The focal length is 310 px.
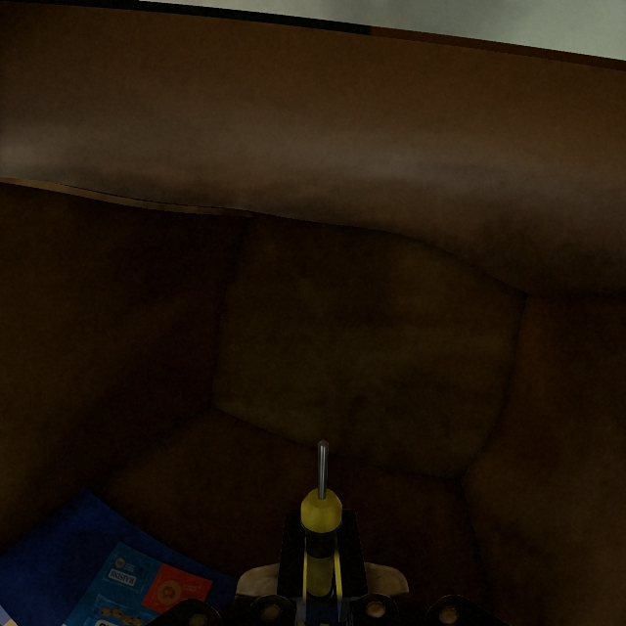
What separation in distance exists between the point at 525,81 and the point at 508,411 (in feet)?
0.795

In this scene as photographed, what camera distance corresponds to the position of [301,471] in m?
0.207

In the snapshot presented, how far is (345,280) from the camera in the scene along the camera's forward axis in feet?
0.712

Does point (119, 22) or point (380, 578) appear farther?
point (380, 578)

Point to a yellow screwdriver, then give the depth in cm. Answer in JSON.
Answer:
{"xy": [319, 588], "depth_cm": 9.7}

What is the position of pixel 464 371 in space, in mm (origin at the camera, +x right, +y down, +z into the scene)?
(111, 43, 210)

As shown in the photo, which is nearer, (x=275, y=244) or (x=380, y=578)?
(x=380, y=578)

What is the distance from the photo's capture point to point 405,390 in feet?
0.723

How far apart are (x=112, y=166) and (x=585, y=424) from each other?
20.4 centimetres

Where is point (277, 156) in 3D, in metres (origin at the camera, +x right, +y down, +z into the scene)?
(-0.008, -0.035, 0.065)

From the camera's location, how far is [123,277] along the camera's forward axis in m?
0.139

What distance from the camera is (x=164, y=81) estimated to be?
0.73 inches

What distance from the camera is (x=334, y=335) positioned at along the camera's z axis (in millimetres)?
225

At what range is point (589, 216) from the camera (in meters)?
0.047

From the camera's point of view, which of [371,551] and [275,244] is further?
[275,244]

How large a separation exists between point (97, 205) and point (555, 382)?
0.811 feet

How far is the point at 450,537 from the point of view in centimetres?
15.6

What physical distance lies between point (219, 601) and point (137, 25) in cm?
16.3
